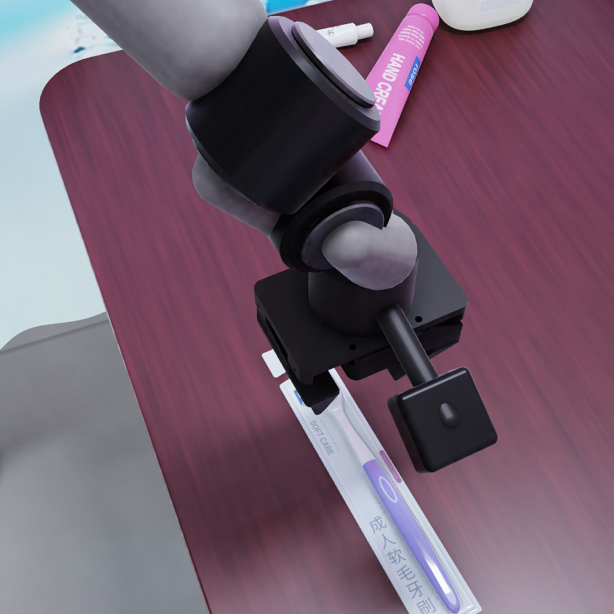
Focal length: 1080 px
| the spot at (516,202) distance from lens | 84.1 cm |
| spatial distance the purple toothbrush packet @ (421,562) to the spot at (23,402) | 105.5 cm |
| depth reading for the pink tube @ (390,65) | 90.5 cm |
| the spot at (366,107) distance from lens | 43.6 cm |
